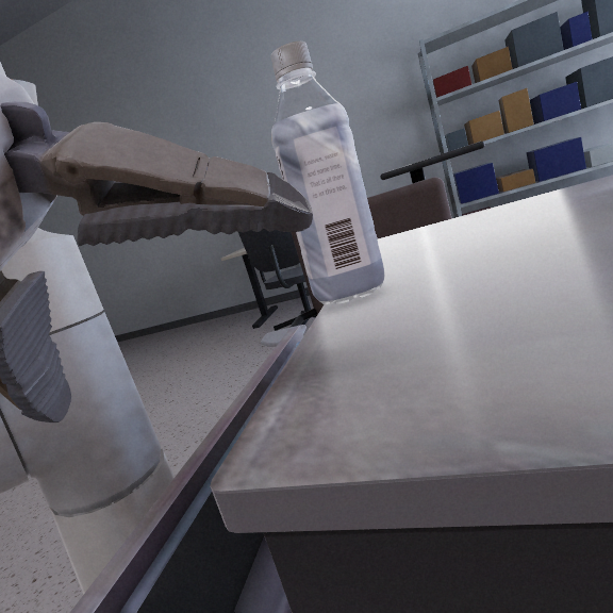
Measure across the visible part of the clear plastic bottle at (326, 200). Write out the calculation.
True size ≈ 18.2 cm
Edge pixels: (295, 70), (350, 300)
Size in the image = √((350 − 295)² + (300 − 70)²) = 236 px
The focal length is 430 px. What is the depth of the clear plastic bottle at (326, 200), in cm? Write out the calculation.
Depth = focal length × true size ÷ size in the image = 430 × 18.2 ÷ 236 = 33.2 cm
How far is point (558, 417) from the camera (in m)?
0.137
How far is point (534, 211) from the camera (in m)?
0.502
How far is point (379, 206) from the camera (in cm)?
114.4
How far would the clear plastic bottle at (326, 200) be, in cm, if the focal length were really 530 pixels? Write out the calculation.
Depth = focal length × true size ÷ size in the image = 530 × 18.2 ÷ 236 = 40.9 cm
